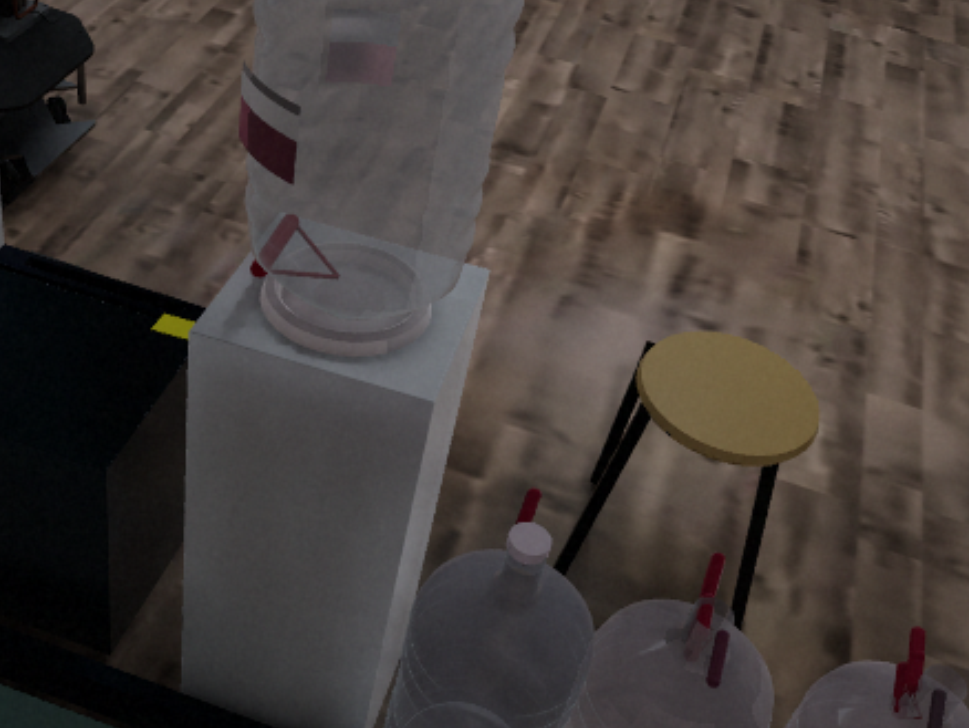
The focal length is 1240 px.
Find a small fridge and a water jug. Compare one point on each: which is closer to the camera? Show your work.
Small fridge: pixel (65, 421), depth ~ 179.9 cm
Water jug: pixel (408, 47), depth ~ 114.6 cm
Comparison: 114.6 < 179.9
Answer: water jug
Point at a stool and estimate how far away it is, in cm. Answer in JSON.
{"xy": [742, 419], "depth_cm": 201.3}
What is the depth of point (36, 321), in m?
1.948
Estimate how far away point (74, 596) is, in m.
1.969
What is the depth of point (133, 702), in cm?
195.6
